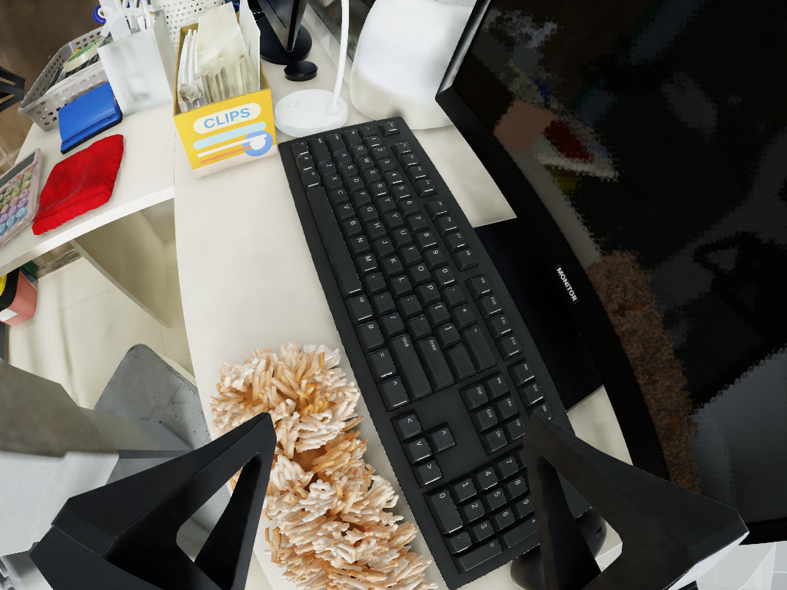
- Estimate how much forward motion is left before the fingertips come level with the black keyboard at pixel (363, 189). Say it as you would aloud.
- two hundred forty-seven millimetres
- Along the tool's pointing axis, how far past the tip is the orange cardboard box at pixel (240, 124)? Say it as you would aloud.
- two hundred forty-five millimetres
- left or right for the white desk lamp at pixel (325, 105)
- left
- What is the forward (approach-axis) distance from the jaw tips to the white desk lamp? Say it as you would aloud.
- three hundred fifty-two millimetres
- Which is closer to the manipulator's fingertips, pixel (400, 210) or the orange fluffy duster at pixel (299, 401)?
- the orange fluffy duster
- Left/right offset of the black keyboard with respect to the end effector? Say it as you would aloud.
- left: thirty-nine millimetres
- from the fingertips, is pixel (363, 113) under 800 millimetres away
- yep
